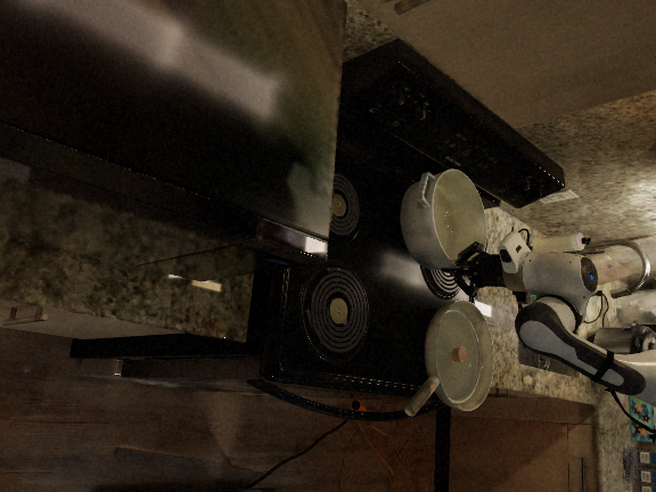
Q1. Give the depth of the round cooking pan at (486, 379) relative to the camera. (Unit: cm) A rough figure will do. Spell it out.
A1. One hundred sixty-eight centimetres

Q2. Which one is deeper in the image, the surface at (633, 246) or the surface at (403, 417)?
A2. The surface at (633, 246)

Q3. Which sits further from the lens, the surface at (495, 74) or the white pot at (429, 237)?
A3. The white pot at (429, 237)

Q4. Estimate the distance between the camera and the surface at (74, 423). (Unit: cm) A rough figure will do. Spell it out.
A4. One hundred eighty centimetres

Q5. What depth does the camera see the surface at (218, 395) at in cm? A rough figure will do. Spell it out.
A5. Two hundred seventeen centimetres

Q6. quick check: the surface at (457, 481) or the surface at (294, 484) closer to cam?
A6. The surface at (294, 484)

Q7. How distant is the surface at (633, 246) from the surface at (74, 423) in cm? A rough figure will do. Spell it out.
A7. One hundred ninety-one centimetres

